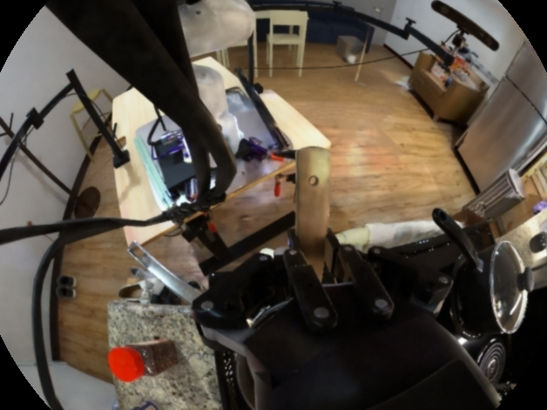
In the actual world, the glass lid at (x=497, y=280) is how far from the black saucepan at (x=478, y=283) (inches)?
Around 1.7 in
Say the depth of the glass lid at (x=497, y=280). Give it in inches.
Around 8.2 in
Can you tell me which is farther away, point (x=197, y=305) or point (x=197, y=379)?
Point (x=197, y=379)
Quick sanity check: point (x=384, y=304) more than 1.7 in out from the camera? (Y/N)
Y
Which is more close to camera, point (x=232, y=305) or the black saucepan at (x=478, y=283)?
Point (x=232, y=305)
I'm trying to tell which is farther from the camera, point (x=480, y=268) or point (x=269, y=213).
Point (x=269, y=213)
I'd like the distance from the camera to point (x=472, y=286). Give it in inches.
Around 10.3 in
